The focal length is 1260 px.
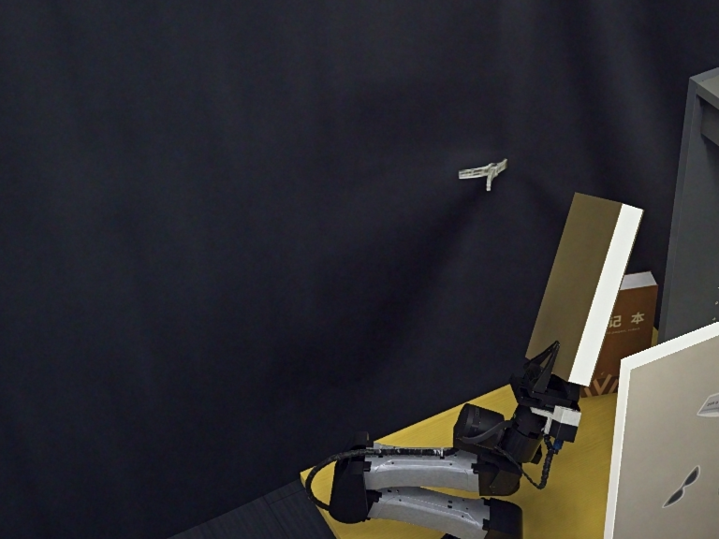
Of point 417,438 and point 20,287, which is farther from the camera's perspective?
point 20,287

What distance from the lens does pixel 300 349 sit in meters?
3.023

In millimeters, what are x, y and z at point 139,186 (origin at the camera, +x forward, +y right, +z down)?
(2542, -446, -168)

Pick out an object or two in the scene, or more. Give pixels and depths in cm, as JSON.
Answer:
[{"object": "book", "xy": [570, 324], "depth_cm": 182.5}]

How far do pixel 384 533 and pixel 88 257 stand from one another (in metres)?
0.856

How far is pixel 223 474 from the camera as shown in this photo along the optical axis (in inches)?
124.34

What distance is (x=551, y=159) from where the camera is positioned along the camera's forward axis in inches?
103.73

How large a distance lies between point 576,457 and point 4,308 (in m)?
1.183

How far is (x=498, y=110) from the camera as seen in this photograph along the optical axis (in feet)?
8.600

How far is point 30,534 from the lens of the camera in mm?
2964

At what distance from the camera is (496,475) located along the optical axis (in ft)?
6.337

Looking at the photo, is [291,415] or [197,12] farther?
[291,415]

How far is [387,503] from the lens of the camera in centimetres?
201.9

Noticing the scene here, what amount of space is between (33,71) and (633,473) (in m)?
1.432

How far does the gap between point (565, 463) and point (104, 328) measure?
103.6 cm

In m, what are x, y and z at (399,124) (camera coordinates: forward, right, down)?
(2.661, 0.084, -0.306)

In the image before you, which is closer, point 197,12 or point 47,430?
point 197,12

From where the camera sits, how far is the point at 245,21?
243.1 cm
